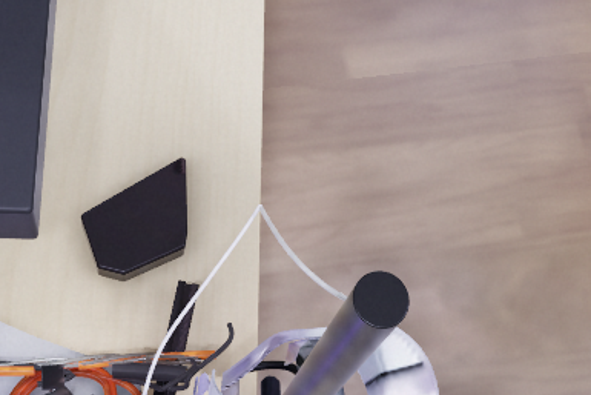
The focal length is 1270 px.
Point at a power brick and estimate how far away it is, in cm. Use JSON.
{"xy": [146, 220], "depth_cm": 121.9}
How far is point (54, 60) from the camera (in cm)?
130.8
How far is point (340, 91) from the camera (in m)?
2.159
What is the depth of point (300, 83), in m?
2.157
